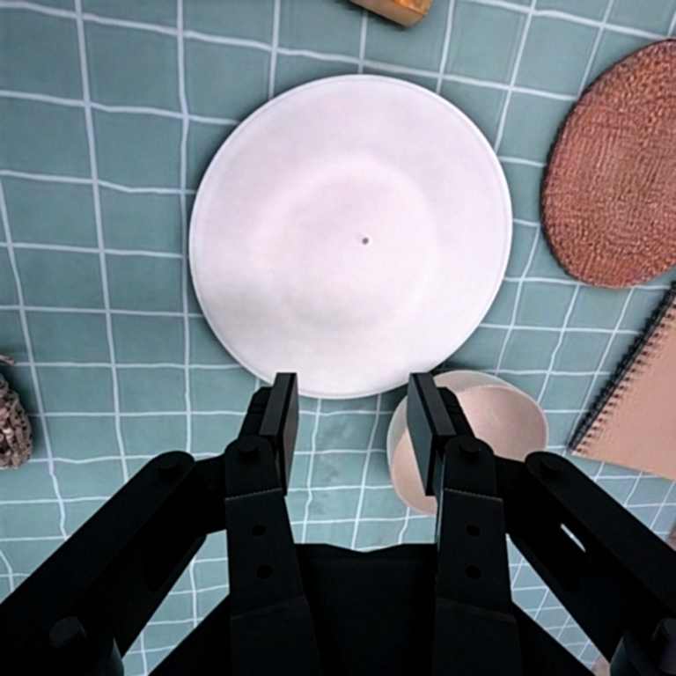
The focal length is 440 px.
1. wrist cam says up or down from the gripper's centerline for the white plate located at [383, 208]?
Up.
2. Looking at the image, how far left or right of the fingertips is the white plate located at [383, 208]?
2.3 cm to the right.
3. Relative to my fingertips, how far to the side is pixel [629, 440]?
26.0 cm to the right.
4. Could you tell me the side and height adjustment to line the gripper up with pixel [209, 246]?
8.1 cm to the left / 2.3 cm up.
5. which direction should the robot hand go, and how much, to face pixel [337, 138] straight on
0.6 cm to the left / 8.0 cm up.
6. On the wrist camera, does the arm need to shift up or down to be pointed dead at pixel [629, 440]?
Down.
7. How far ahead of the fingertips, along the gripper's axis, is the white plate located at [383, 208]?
16.0 cm.
